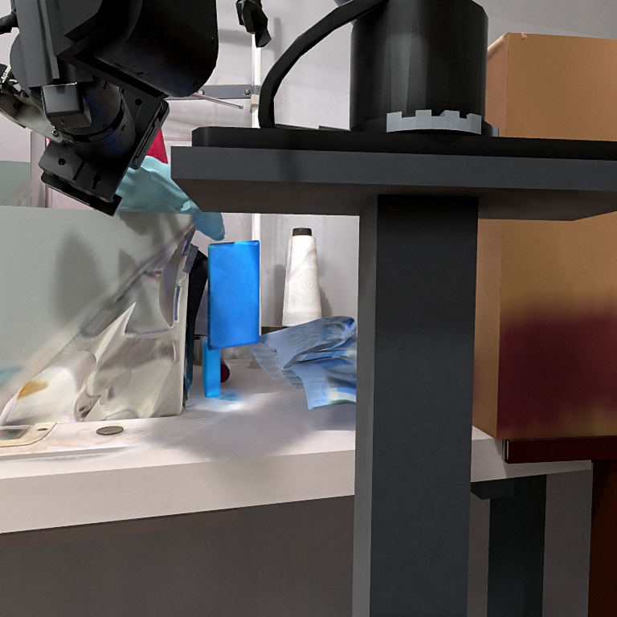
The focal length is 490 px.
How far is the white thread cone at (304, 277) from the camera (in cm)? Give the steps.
Real span ≈ 5.9 cm
Edges: (286, 277), (318, 277)
Apparent span = 318 − 286 = 32 px
Distance from the camera = focal length × real span ÷ apparent span = 490 × 5.9 ÷ 32 = 90.3 cm
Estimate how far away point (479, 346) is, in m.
0.483
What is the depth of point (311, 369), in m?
0.514
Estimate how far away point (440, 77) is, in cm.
20.1
